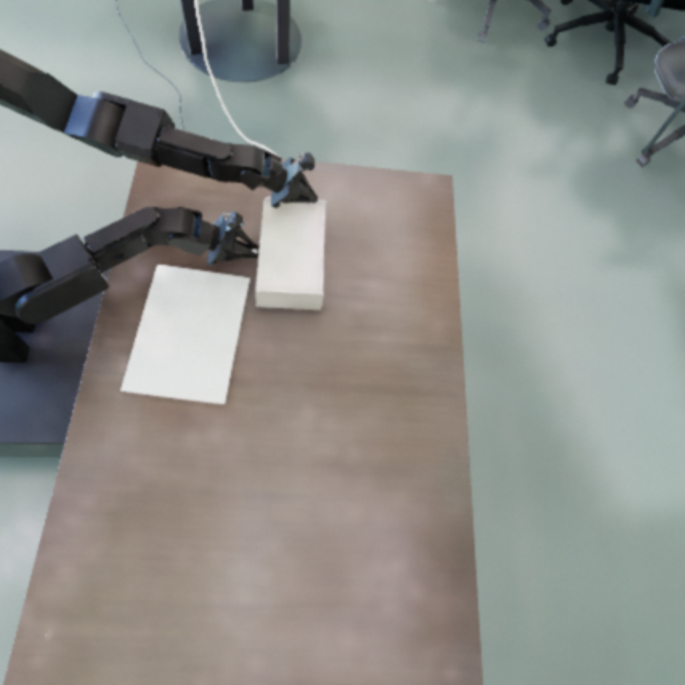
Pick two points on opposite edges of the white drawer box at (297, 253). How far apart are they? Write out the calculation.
True span ≈ 15.0 cm
Edge pixels: (255, 252), (323, 254)
Span in pixels = √((323 − 255)² + (254 − 252)²) = 68 px
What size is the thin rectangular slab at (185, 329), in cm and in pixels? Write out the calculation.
True span ≈ 29.4 cm
Edge pixels: (172, 397), (198, 269)
Span in pixels = √((198 − 172)² + (397 − 269)²) = 131 px
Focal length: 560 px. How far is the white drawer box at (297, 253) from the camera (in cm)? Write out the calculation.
Depth = focal length × true span ÷ span in pixels = 560 × 15.0 ÷ 68 = 123.5 cm
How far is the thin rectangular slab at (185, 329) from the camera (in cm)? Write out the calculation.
Depth = focal length × true span ÷ span in pixels = 560 × 29.4 ÷ 131 = 125.7 cm
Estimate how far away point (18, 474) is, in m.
1.73
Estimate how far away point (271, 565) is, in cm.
102.2
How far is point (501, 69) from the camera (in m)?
2.75
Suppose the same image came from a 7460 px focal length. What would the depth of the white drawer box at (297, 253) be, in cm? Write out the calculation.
Depth = focal length × true span ÷ span in pixels = 7460 × 15.0 ÷ 68 = 1645.6 cm
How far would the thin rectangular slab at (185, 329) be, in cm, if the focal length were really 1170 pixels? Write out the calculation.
Depth = focal length × true span ÷ span in pixels = 1170 × 29.4 ÷ 131 = 262.6 cm
